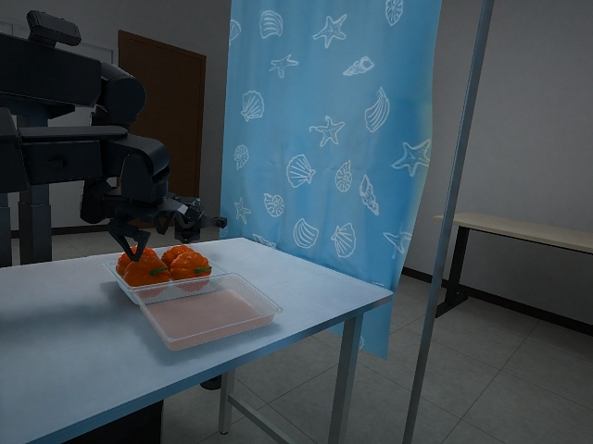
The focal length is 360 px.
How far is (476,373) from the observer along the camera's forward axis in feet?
6.462

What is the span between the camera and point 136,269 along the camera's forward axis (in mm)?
715

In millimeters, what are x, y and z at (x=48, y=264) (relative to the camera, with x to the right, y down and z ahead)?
(-601, 102, 883)

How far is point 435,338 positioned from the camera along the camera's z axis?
2326mm

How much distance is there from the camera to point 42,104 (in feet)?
3.032

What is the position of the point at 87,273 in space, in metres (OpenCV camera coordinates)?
(-0.488, 0.120, 0.851)

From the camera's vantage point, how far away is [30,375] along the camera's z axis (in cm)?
48.5

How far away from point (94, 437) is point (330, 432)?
650 mm

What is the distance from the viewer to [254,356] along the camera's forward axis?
23.78 inches

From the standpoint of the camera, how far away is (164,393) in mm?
492

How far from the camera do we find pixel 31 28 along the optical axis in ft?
2.387

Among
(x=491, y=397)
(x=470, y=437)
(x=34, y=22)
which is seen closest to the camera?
(x=34, y=22)

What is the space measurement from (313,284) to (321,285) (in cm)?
1.9

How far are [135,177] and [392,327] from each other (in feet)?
7.079

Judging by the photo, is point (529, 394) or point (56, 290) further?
point (529, 394)

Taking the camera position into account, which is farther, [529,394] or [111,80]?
[529,394]

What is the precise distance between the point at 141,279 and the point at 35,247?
0.472 metres
